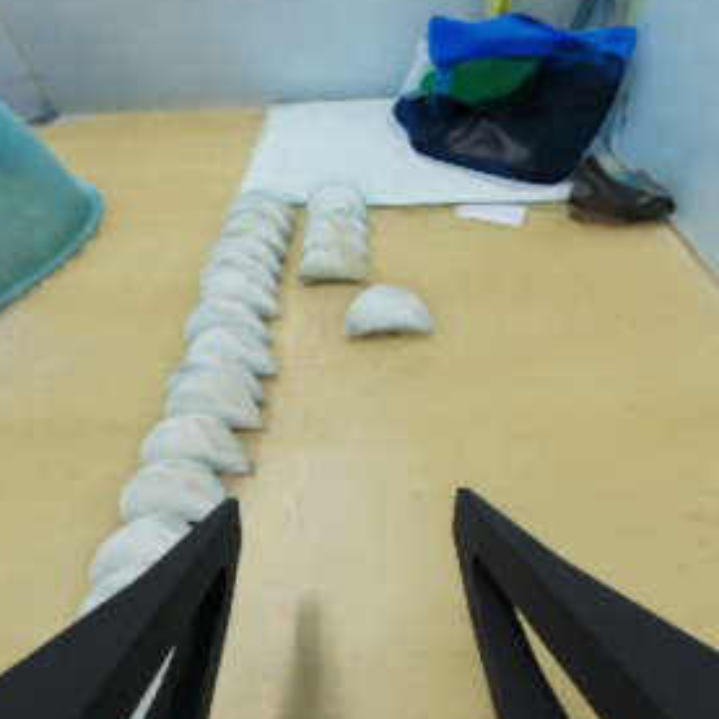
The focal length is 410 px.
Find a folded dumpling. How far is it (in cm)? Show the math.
Location: (338, 260)
Edge pixels: (301, 261), (363, 258)
Size in pixels = √((363 - 301)² + (261 - 258)²) = 62 px
Physical size ≈ 3.6 cm
Distance = focal length × physical size / size in pixels = 410 × 3.6 / 62 = 23.8 cm
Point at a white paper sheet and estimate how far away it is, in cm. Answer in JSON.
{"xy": [336, 125], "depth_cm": 36.7}
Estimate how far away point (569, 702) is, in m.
0.123
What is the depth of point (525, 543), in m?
0.072
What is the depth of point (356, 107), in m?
0.391
